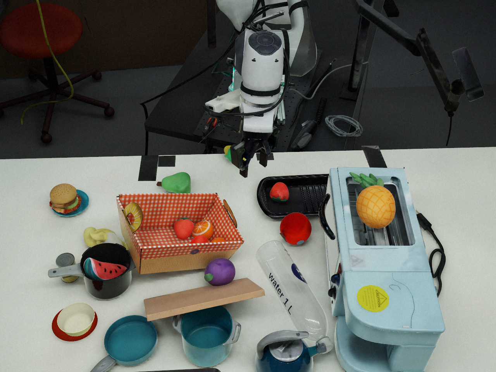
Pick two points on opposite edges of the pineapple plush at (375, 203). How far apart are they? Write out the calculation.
Physical span ≈ 8.2 cm
Edge pixels: (356, 207), (394, 200)
Apparent span = √((394 − 356)² + (207 − 200)²) = 39 px
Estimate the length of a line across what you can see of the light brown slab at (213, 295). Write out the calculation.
Physical span ≈ 25.1 cm
Edge pixels: (145, 310), (259, 286)
Apparent span = √((259 − 145)² + (310 − 286)²) = 116 px
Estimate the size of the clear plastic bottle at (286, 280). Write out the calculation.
Physical span ≈ 26.5 cm
Edge pixels: (264, 243), (320, 338)
Apparent span = √((320 − 264)² + (338 − 243)²) = 110 px
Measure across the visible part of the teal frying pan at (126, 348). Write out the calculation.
Physical span ≈ 10.7 cm
Edge pixels: (116, 320), (126, 366)
Apparent span = √((126 − 116)² + (366 − 320)²) = 47 px
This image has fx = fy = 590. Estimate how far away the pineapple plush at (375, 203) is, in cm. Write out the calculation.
Depth = focal length × physical span ÷ apparent span = 590 × 8.2 ÷ 39 = 124.1 cm
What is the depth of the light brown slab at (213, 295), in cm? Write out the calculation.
Depth = focal length × physical span ÷ apparent span = 590 × 25.1 ÷ 116 = 127.7 cm
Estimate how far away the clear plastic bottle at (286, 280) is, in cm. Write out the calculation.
Depth = focal length × physical span ÷ apparent span = 590 × 26.5 ÷ 110 = 142.1 cm
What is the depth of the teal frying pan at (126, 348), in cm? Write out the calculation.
Depth = focal length × physical span ÷ apparent span = 590 × 10.7 ÷ 47 = 134.3 cm
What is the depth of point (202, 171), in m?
1.693
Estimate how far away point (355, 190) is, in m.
1.406
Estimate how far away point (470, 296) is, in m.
1.404
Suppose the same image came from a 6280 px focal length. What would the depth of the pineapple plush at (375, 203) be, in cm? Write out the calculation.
Depth = focal length × physical span ÷ apparent span = 6280 × 8.2 ÷ 39 = 1320.4 cm
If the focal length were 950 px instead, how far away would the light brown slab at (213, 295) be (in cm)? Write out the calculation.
Depth = focal length × physical span ÷ apparent span = 950 × 25.1 ÷ 116 = 205.6 cm
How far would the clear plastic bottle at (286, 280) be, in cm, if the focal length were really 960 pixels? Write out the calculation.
Depth = focal length × physical span ÷ apparent span = 960 × 26.5 ÷ 110 = 231.3 cm
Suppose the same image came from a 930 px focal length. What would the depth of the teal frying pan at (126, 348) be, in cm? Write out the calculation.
Depth = focal length × physical span ÷ apparent span = 930 × 10.7 ÷ 47 = 211.7 cm
